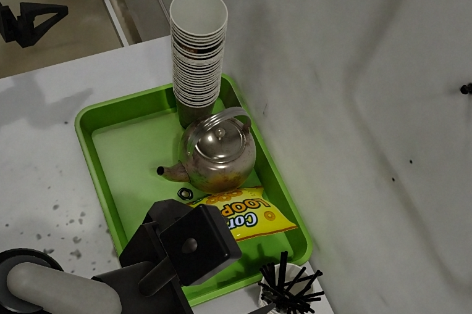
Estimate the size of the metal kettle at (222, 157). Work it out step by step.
Real span ~ 11.9 cm
Edge pixels: (185, 130), (248, 176)
Span in pixels = sqrt((248 - 185)**2 + (176 - 130)**2) = 78 px
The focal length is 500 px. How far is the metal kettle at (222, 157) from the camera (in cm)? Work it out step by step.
Distance from the camera = focal length * real span / span in pixels = 500 * 11.9 / 78 = 76.3 cm
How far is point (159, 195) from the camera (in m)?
0.790
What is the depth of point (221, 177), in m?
0.729
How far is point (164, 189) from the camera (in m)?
0.795
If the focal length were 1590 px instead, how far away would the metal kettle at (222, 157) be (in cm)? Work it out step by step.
Distance from the camera = focal length * real span / span in pixels = 1590 * 11.9 / 78 = 242.6 cm
